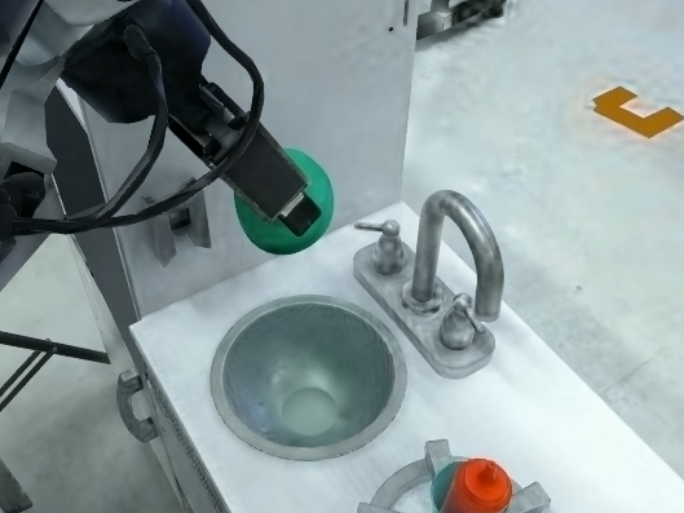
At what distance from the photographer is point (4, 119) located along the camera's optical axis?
332mm

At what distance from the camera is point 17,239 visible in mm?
833

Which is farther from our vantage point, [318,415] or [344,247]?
[344,247]

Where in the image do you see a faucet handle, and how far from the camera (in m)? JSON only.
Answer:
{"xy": [459, 331], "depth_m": 0.655}

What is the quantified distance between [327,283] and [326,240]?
5.5cm

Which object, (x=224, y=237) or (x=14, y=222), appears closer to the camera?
(x=14, y=222)

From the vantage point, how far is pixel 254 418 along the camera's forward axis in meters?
0.693

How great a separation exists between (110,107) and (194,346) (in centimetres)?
33.7

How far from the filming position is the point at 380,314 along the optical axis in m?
0.714

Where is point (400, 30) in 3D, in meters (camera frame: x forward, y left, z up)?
(0.655, -0.048, 0.189)

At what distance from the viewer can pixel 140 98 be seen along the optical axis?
381mm

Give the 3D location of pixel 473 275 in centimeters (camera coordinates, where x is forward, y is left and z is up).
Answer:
(74.7, -12.3, -1.8)

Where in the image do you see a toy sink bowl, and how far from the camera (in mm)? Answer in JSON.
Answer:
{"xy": [286, 362], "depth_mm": 736}

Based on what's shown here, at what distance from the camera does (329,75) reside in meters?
0.643

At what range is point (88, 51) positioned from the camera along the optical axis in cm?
36.2

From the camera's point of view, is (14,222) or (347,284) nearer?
(14,222)

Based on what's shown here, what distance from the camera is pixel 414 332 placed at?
683 millimetres

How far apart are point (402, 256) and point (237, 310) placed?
158 millimetres

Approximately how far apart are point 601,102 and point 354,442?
1.277m

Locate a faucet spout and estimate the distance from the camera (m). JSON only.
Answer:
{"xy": [448, 207], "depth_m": 0.579}
